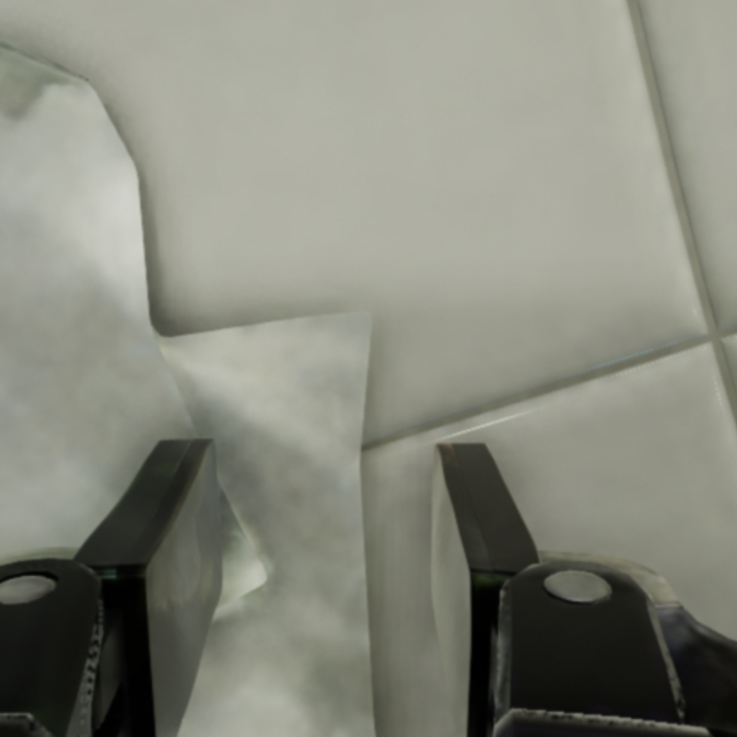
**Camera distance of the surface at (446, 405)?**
0.123 m.

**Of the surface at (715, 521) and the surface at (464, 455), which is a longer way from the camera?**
The surface at (715, 521).

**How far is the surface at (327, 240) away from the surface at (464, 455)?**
0.034 m.

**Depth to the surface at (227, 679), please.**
0.128 m.

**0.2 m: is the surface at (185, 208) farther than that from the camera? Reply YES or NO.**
NO.

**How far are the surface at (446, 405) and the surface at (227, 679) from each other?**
0.050 m.

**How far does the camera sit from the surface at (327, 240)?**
0.117 m.

